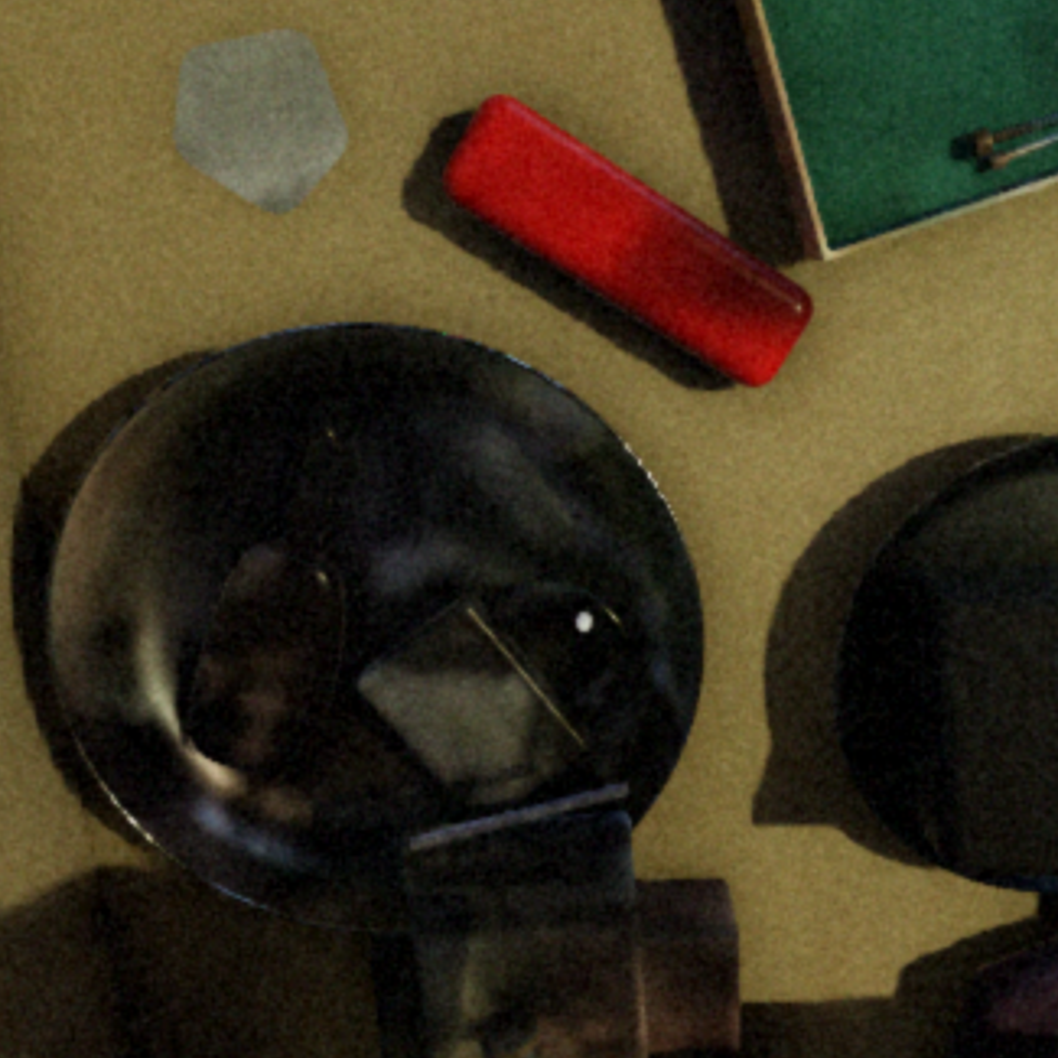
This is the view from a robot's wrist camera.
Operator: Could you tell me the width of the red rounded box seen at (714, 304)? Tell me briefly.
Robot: About 22 millimeters.
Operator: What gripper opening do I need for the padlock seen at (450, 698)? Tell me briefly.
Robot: I'd say 53 millimeters.
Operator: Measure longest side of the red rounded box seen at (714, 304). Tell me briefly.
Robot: 72 millimeters.
